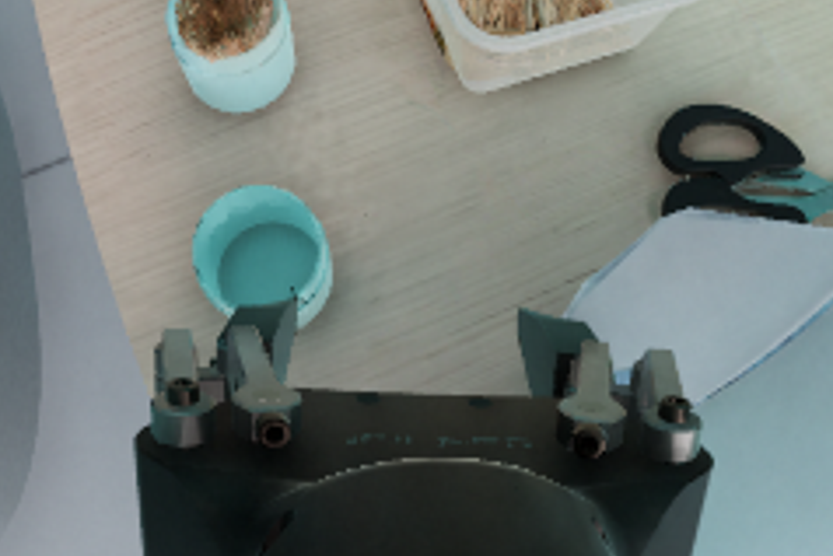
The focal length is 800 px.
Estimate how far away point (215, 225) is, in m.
0.307
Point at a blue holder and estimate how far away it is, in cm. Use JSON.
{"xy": [260, 232], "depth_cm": 34.1}
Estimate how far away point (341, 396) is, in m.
0.139
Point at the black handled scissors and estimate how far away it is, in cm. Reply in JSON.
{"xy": [799, 208], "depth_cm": 34.4}
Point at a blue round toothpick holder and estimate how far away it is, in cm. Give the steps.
Position in the image: (211, 82)
Endpoints: (175, 55), (290, 16)
Size in the image = √((290 − 175)² + (55 − 16)²) = 121 px
Real size ≈ 5.1 cm
Depth = focal length × real size / size in the image = 800 × 5.1 / 121 = 33.7 cm
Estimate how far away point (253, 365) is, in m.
0.134
